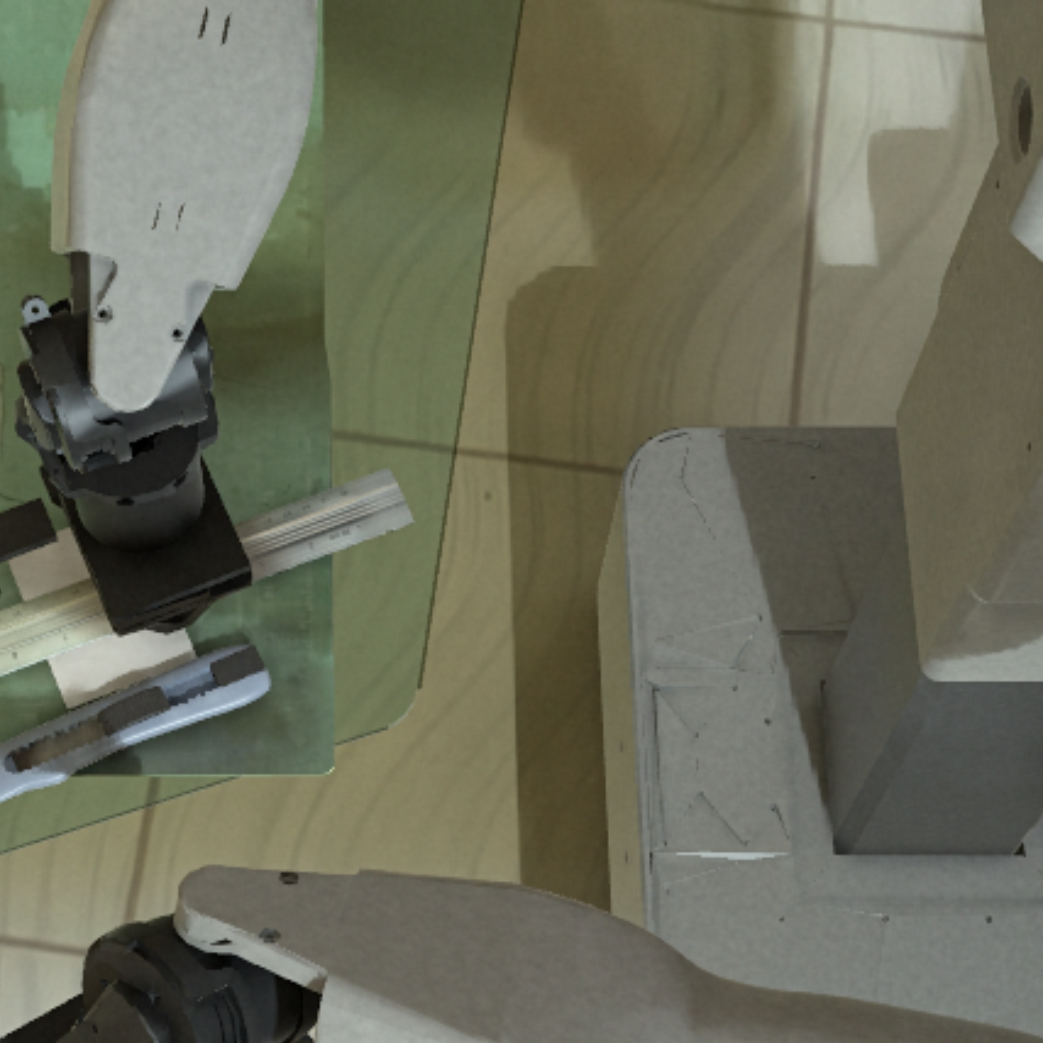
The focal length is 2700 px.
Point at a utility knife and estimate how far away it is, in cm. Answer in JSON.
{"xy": [40, 748], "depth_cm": 126.0}
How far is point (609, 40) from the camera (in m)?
2.30
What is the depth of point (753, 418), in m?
2.15
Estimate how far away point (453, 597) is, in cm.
209.3
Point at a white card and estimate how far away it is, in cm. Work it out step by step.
Location: (106, 675)
Edges: (59, 684), (187, 634)
Span in the image = √((187 - 59)² + (684 - 634)²) = 137 px
Real span ≈ 6.6 cm
Distance from the camera = focal length × real span / span in the image = 2700 × 6.6 / 137 = 130.1 cm
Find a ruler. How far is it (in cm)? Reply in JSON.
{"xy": [1, 648], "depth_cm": 128.3}
